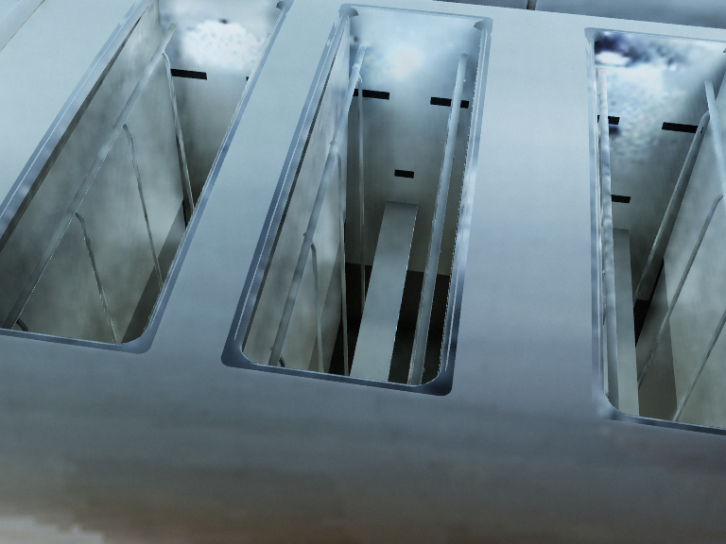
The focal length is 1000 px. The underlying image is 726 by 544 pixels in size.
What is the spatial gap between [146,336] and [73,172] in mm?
69

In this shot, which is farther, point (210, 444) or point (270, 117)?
point (270, 117)

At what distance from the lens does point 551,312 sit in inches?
7.37

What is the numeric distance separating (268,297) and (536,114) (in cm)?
7.8

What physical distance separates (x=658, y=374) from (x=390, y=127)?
11.2 centimetres

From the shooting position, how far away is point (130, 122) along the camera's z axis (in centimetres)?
26.8

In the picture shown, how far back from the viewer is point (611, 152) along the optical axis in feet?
0.955

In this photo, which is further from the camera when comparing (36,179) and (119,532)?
(36,179)

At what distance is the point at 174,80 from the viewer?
11.67 inches

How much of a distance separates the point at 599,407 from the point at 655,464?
0.53 inches

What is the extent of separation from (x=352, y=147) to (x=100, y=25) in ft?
0.276

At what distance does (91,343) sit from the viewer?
0.179 metres

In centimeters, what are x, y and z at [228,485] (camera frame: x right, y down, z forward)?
(-2.2, 3.5, 16.1)

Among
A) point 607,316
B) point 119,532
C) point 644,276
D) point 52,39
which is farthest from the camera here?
point 644,276

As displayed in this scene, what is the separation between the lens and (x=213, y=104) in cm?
30.0

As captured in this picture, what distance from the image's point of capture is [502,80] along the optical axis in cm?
24.3

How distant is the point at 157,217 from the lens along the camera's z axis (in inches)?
11.93

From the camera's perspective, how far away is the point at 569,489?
0.162 meters

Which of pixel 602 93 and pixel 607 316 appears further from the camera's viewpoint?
pixel 602 93

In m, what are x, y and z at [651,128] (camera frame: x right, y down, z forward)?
(0.082, -0.041, 0.283)

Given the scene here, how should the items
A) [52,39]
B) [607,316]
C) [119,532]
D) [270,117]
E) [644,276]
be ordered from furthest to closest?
[644,276] > [52,39] > [270,117] > [607,316] > [119,532]

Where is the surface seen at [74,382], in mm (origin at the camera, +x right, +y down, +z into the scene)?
(-51, 19, 174)

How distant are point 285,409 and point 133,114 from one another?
12.9 centimetres
